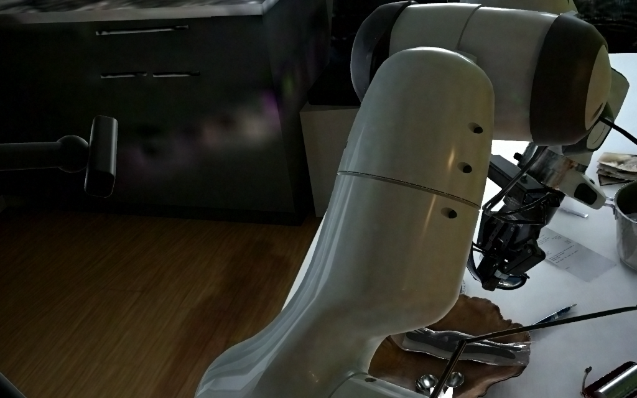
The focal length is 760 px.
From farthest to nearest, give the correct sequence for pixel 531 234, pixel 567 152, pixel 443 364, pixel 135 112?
pixel 135 112
pixel 443 364
pixel 531 234
pixel 567 152

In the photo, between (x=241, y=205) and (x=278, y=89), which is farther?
(x=241, y=205)

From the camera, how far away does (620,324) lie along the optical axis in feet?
3.938

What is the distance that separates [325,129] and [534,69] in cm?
218.7

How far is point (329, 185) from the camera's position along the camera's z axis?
9.437 ft

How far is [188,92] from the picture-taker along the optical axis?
2.699m

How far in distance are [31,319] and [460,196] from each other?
2441 millimetres

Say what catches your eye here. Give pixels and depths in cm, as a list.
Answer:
- paper receipt (593, 264): 133.6 cm
- stacked rectangular sheets (615, 160): 158.9 cm
- clear wrapped packet (503, 354): 111.3 cm

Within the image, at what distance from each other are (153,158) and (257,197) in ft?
1.431

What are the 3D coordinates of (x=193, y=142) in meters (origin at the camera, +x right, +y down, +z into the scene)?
(-0.465, -0.211, 2.810)

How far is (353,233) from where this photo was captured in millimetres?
525

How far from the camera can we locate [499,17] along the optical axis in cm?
60.5

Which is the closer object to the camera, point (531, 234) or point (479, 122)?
point (479, 122)

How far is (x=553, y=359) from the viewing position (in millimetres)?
1156

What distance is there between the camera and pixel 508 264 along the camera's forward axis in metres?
1.096

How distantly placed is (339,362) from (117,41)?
234.7cm

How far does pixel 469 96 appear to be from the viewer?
53.2 cm

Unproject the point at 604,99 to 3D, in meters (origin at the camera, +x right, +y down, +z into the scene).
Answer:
(0.224, -0.078, 0.594)
